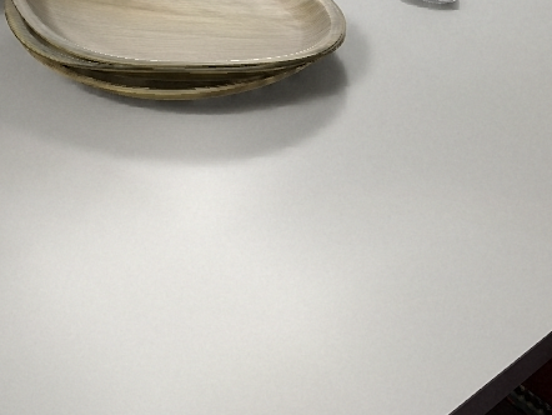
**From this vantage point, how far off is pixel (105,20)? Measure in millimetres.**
Pixel (105,20) sits about 676mm away.

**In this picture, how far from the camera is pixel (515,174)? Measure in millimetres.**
Depth: 609mm.

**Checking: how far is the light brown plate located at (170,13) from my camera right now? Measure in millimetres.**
714mm.

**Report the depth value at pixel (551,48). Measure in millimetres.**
Pixel (551,48) sits about 803mm away.

